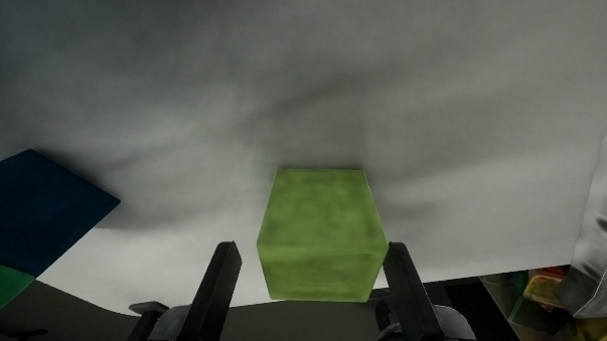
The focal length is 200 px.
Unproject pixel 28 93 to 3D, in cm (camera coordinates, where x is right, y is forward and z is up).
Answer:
(-13.8, 10.4, 3.9)

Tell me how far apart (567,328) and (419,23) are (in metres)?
1.31

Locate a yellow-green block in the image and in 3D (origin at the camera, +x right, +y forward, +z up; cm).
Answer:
(327, 229), at (1.1, 8.7, -2.6)

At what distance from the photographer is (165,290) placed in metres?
0.24

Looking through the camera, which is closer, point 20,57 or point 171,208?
point 20,57

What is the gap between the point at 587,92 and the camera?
8.8 centimetres

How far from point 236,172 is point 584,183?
0.727 ft

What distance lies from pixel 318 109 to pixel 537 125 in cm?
11.5

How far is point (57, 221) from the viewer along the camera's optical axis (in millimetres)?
120

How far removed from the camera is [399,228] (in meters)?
0.15

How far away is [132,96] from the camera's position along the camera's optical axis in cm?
10.2

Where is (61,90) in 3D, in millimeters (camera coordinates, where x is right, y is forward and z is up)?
(-119, 102, 40)

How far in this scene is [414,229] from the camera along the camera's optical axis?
0.15 metres

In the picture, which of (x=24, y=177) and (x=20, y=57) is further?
(x=24, y=177)

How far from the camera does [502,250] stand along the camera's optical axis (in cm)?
16.5

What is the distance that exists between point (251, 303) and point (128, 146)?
22.6cm

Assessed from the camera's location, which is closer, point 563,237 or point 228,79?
point 228,79

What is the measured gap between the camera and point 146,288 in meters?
0.24

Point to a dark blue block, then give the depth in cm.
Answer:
[35,205], 11.5 cm
